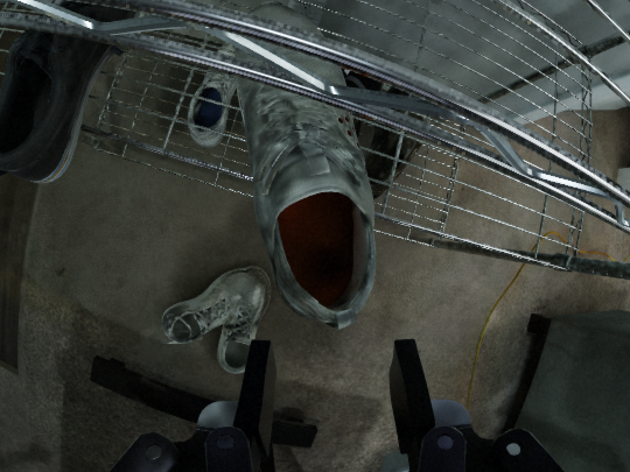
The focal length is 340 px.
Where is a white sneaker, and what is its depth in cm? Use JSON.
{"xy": [314, 155], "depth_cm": 22.1}
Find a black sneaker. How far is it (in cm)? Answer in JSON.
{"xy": [64, 71], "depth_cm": 22.3}
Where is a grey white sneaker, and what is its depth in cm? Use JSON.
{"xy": [239, 335], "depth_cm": 77.2}
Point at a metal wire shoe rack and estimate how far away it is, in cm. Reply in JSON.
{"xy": [429, 97], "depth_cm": 6.1}
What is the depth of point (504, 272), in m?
1.058
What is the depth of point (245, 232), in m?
0.890
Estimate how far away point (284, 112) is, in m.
0.251
